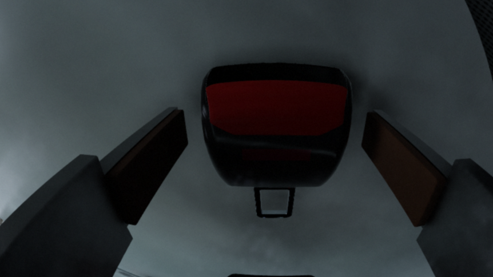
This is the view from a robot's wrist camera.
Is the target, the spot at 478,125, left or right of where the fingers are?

For the spot at 478,125, it's right.

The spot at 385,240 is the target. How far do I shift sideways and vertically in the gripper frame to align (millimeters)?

Move the gripper 114 mm right and 142 mm down.

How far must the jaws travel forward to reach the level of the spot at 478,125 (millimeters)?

Close to 14 mm.

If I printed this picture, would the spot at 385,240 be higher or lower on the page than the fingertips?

In the picture, the spot at 385,240 appears lower than the fingertips.

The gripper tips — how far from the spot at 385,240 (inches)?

Close to 7.5 in.

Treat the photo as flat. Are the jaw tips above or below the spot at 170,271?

In the photo, the jaw tips are above the spot at 170,271.

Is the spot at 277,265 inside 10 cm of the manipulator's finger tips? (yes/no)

No

